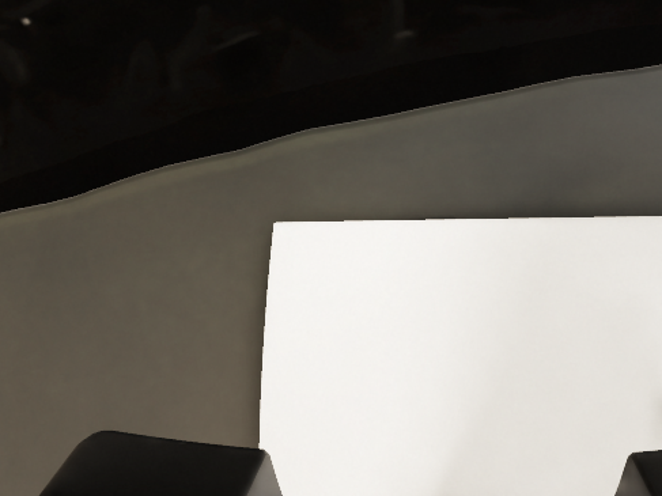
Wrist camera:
Estimate the distance between the camera and the spot at pixel column 605, row 196. No need to be exact. Use a full sentence.
=> Seen from the camera, the spot at pixel column 605, row 196 lies at a depth of 21 cm.
Can you tell if the spot at pixel column 510, row 483 is closer to the camera than the spot at pixel column 571, row 182?
=> Yes
Next, the distance between the spot at pixel column 510, row 483 and the spot at pixel column 571, row 182. No need to be exact. Use a full sentence.
=> In the real scene, the spot at pixel column 510, row 483 and the spot at pixel column 571, row 182 are separated by 11 cm, point to point.
